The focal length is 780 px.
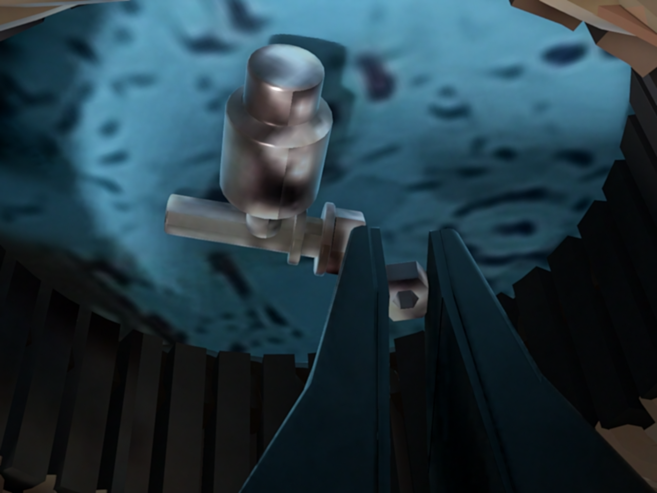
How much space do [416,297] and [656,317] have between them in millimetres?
26

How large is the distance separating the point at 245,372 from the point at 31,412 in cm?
3.3

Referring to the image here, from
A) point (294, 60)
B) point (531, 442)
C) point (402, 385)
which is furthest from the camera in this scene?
point (402, 385)

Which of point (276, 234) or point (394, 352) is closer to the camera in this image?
point (276, 234)

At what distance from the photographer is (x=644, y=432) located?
3.52 inches

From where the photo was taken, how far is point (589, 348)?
0.311ft

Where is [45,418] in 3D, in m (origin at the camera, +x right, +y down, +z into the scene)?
(-0.035, 0.021, 0.096)

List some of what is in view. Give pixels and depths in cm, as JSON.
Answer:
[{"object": "stepped metal cylinder", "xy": [293, 117], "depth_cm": 8.0}]

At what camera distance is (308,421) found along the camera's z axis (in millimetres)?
62

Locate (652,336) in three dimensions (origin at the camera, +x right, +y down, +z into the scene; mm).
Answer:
(35, 10, 85)

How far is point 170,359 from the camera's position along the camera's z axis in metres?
0.116

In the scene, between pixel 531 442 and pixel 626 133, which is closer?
pixel 531 442

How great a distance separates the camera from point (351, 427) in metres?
0.061

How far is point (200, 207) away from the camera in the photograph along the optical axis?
0.097 meters

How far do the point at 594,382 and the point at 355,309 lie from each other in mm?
35

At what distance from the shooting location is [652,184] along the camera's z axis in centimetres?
8.4

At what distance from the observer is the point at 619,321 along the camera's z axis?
0.298ft

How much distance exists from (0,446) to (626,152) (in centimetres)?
7.9
